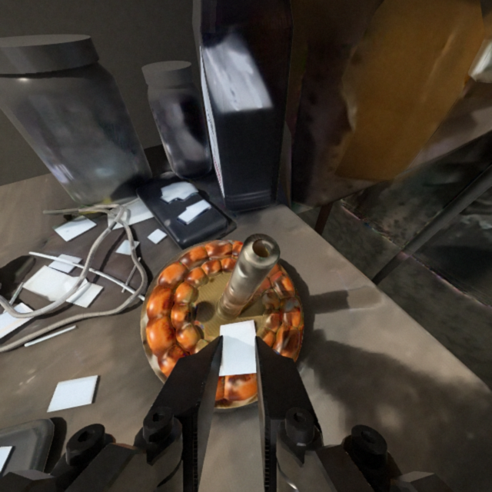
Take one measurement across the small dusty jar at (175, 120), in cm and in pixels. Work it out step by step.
Real span ~ 6.6 cm
Edges: (156, 125), (203, 113)
Span in the image = sqrt((203 - 156)**2 + (125 - 113)**2) = 49 px
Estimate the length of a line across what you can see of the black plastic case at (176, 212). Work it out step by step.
Real span ~ 6.7 cm
Edges: (161, 225), (199, 195)
Span in the image = sqrt((199 - 161)**2 + (225 - 195)**2) = 48 px
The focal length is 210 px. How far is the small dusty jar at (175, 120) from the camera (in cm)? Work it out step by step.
Distance = focal length * real span / span in the image = 210 * 6.6 / 49 = 28.3 cm
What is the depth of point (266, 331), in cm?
15.7
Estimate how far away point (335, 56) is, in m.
0.22
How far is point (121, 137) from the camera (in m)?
0.25
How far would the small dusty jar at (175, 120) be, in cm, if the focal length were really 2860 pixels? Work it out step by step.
Distance = focal length * real span / span in the image = 2860 * 6.6 / 49 = 385.2 cm
